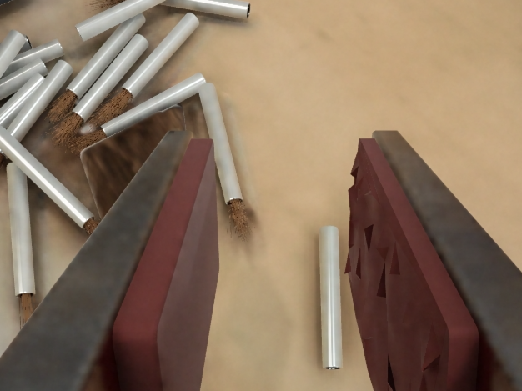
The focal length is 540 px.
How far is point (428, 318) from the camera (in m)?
0.040
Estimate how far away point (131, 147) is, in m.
0.126
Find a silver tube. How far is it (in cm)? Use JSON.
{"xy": [333, 290], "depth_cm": 11.3}
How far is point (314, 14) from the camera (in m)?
0.146
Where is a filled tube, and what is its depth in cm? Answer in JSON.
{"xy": [112, 51], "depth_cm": 13.9}
